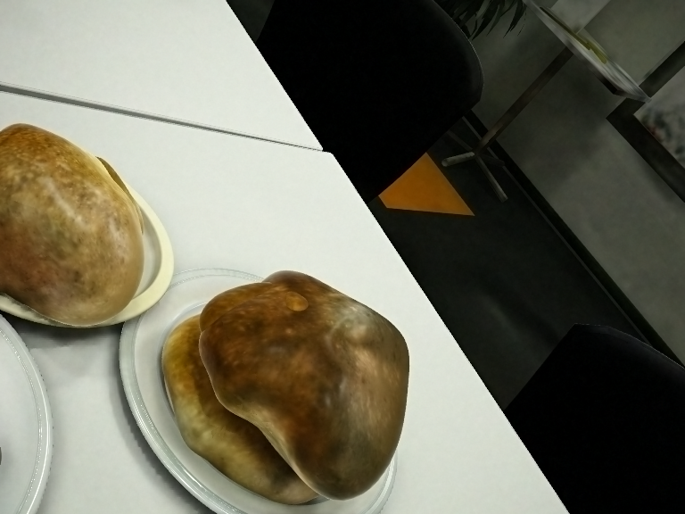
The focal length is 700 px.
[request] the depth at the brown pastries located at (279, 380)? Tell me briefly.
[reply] The brown pastries located at (279, 380) sits 0.337 m from the camera.
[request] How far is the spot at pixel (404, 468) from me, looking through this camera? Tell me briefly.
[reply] The z-distance from the camera to the spot at pixel (404, 468) is 0.464 m.
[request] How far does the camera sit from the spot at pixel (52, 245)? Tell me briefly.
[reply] Along the camera's viewing axis, the spot at pixel (52, 245) is 0.333 m out.
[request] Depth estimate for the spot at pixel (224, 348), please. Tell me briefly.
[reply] Measured from the camera, the spot at pixel (224, 348) is 0.345 m away.
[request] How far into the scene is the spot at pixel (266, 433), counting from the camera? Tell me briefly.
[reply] Measured from the camera, the spot at pixel (266, 433) is 0.356 m away.
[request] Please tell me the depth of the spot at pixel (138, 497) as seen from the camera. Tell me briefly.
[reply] The estimated depth of the spot at pixel (138, 497) from the camera is 0.335 m.
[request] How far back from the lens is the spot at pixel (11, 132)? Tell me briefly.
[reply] The estimated depth of the spot at pixel (11, 132) from the camera is 0.347 m.
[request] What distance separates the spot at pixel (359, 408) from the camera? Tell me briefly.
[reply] The estimated depth of the spot at pixel (359, 408) from the camera is 0.345 m.
